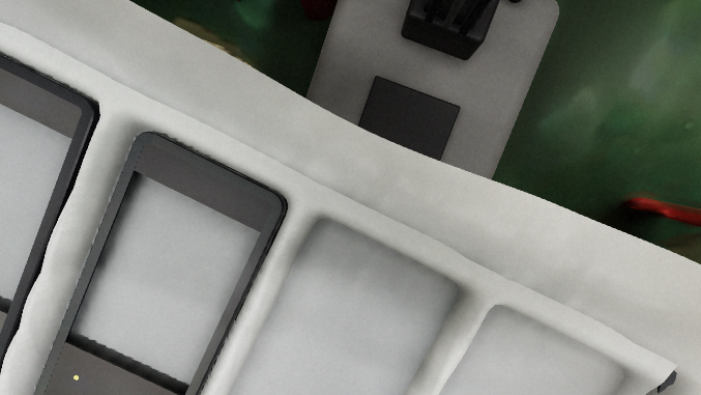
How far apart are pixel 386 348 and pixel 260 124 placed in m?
0.12

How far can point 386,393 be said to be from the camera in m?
0.15

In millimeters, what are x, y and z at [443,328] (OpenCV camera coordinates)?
(47, 67, 148)

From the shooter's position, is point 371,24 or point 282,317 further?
point 371,24

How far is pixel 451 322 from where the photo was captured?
145mm

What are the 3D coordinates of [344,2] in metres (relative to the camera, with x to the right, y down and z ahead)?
(-0.014, -0.408, 0.721)

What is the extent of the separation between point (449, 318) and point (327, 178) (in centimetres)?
9.1

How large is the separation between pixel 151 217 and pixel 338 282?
9.8 cm

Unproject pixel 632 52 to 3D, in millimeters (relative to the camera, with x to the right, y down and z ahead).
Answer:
(761, -379, 900)

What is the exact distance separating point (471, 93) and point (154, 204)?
70.3 cm

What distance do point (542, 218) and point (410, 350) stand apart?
0.09 m

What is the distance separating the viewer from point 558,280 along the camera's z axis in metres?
0.14

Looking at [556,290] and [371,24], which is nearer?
[556,290]

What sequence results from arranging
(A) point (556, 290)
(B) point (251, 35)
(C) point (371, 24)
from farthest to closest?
(B) point (251, 35)
(C) point (371, 24)
(A) point (556, 290)

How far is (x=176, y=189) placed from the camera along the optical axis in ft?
0.47

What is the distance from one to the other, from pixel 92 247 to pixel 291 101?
11.7 cm

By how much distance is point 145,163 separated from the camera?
14.4 cm

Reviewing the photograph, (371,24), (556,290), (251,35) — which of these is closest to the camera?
(556,290)

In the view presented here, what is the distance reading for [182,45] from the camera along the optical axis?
0.14 meters

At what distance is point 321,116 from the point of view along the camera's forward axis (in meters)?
0.14

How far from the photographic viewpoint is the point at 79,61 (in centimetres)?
13.9

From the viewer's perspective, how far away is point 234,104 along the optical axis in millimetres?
137

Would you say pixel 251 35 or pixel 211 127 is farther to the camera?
pixel 251 35
